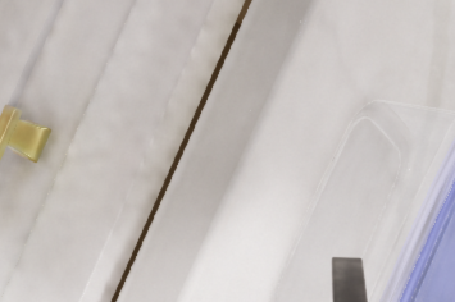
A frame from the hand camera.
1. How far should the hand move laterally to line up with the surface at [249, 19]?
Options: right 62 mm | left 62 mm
left 62 mm
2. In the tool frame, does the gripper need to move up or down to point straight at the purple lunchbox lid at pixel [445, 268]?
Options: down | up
down
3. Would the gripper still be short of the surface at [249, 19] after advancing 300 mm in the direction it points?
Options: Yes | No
No
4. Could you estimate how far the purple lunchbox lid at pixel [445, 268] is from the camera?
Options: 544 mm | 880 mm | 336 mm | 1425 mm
336 mm
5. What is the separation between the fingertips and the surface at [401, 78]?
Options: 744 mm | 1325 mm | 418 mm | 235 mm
235 mm
